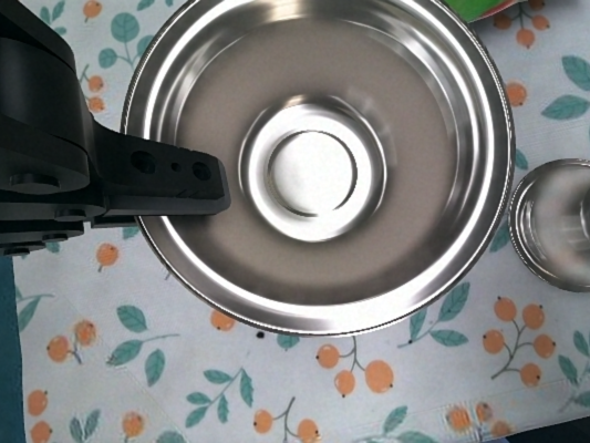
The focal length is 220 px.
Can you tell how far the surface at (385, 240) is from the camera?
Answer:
9.3cm
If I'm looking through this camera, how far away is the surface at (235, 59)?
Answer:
9.2cm
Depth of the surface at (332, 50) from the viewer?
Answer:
9.8cm
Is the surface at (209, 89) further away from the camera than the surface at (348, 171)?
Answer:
Nope
